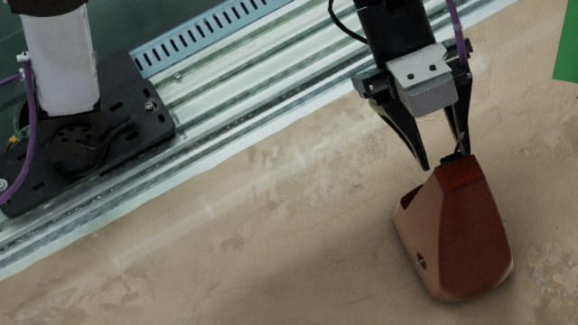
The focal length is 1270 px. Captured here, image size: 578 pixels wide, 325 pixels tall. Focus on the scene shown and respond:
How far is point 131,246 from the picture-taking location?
1302mm

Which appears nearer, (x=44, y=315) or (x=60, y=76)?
(x=60, y=76)

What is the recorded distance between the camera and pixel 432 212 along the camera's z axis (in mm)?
1129

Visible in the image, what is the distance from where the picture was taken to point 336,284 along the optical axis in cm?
126.3

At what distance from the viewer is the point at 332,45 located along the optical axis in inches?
53.90

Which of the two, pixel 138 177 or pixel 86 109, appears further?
pixel 138 177

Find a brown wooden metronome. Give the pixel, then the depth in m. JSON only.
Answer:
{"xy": [444, 232], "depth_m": 1.130}

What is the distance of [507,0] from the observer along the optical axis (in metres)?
1.382

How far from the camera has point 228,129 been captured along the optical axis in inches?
53.56

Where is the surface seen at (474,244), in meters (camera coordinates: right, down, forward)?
(0.170, 0.075, 1.164)

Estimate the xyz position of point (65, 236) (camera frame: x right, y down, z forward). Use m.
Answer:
(-0.235, 0.078, 1.334)

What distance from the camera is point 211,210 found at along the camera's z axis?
130.7 centimetres

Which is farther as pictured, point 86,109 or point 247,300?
point 247,300

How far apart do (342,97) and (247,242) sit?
0.186 m

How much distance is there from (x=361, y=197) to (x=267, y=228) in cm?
10.1

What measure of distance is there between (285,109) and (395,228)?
0.190 m

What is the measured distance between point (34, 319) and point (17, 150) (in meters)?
0.181

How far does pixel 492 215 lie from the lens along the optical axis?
1135mm
